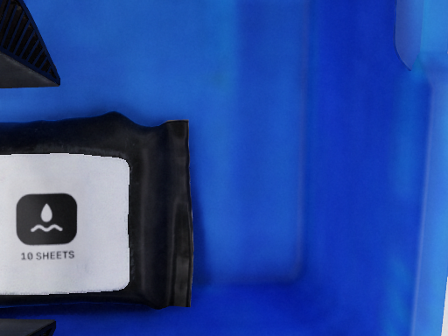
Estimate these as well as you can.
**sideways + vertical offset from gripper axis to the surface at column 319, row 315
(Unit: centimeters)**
right: 11.2 cm, down: 4.7 cm

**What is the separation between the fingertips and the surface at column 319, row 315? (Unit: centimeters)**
12.3 cm

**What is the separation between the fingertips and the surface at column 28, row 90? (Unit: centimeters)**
5.0 cm

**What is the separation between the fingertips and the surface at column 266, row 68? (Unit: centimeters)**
11.1 cm

